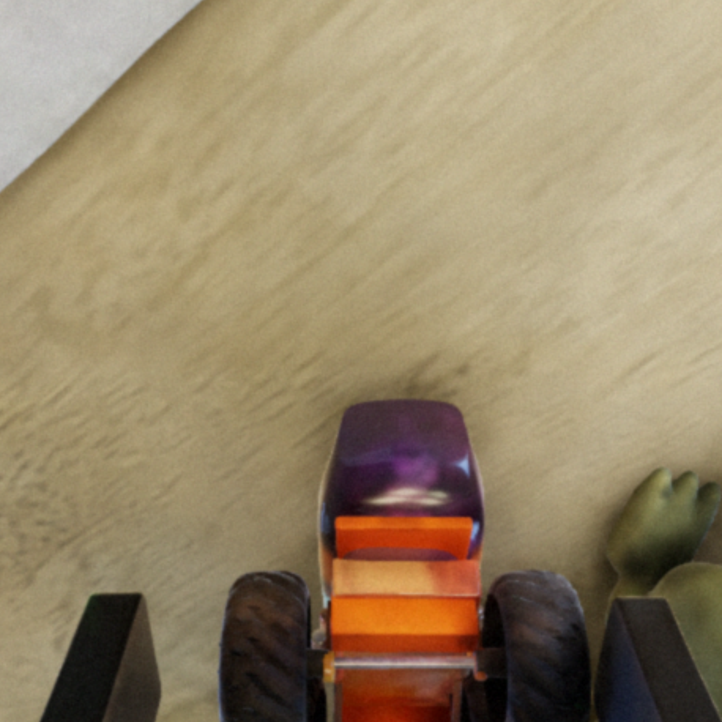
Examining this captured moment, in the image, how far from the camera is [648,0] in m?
0.119

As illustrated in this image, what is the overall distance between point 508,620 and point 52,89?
99 mm

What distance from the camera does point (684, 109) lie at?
0.413 feet

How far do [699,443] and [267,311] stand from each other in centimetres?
8.3

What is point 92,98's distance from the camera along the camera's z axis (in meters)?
0.121

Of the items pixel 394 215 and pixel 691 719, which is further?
pixel 394 215

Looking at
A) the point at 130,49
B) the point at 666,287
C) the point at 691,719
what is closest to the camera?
the point at 691,719

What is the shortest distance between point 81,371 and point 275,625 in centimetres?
5.9

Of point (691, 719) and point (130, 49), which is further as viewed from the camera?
point (130, 49)

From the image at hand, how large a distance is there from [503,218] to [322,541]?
5.8 cm

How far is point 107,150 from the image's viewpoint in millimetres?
127

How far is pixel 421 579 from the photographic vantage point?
12.7cm

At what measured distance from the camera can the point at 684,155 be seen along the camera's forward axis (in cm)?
12.9

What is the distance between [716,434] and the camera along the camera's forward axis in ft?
0.498

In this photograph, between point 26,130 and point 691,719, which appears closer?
point 691,719

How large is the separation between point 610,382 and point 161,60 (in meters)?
0.089

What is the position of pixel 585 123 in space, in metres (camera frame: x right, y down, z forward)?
(0.033, -0.035, 0.127)

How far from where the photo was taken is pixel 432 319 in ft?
0.460

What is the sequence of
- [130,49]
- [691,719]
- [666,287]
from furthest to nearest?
[666,287] → [130,49] → [691,719]

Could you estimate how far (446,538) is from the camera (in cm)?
12.4

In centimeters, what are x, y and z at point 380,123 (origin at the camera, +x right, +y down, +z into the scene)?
(0.3, -3.5, 12.6)

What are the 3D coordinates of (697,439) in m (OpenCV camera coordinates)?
(0.062, 0.015, 0.152)

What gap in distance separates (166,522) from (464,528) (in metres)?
0.065
